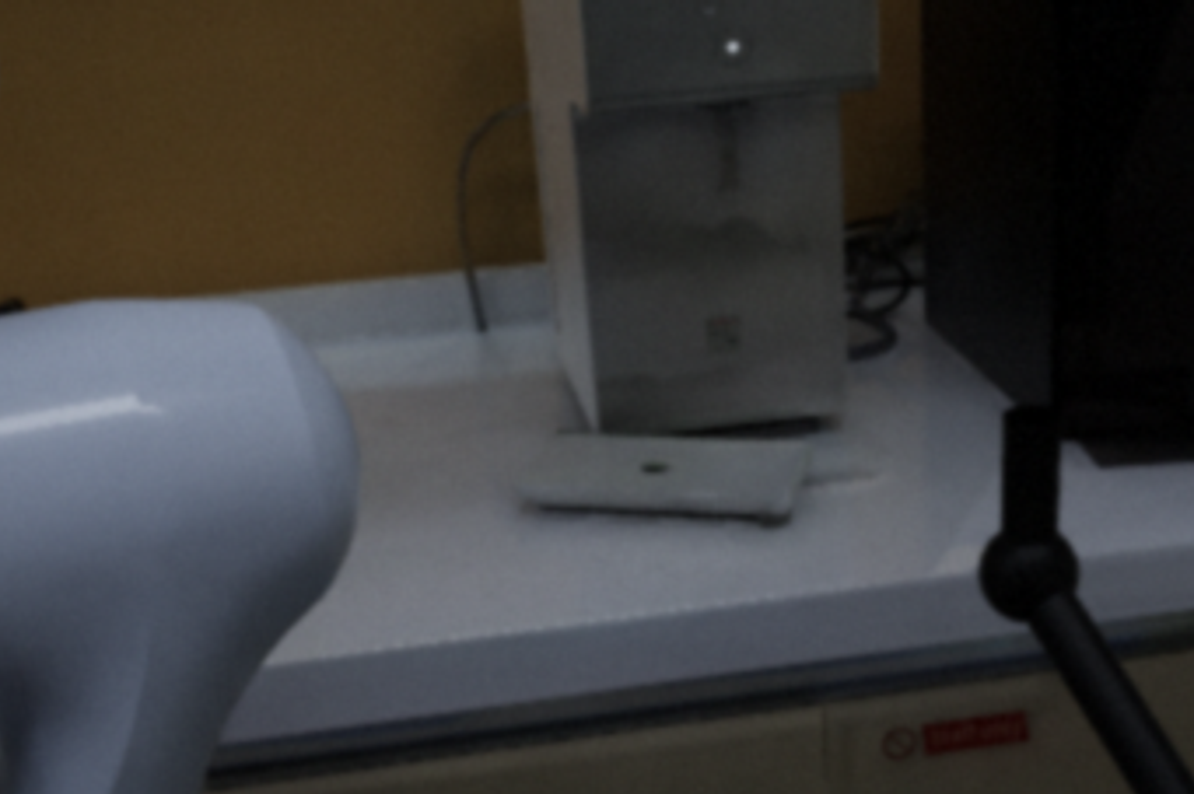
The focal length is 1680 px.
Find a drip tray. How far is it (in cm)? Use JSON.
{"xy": [614, 463], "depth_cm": 111.4}
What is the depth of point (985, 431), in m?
1.20
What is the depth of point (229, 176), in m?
1.43
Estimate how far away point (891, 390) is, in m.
1.29
